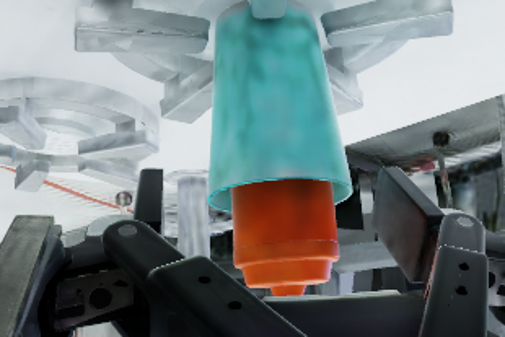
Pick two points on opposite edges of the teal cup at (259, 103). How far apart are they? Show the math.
Real size ≈ 4.1 cm
Opposite edges: (211, 106), (333, 99)
Apparent size = √((333 − 211)² + (106 − 99)²) = 122 px
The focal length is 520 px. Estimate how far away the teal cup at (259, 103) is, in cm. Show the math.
Depth = focal length × real size / apparent size = 520 × 4.1 / 122 = 17.5 cm
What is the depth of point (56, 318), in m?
0.11
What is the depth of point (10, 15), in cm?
20.3
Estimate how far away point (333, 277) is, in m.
1.13
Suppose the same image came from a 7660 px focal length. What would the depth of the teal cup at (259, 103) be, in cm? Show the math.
Depth = focal length × real size / apparent size = 7660 × 4.1 / 122 = 257.4 cm
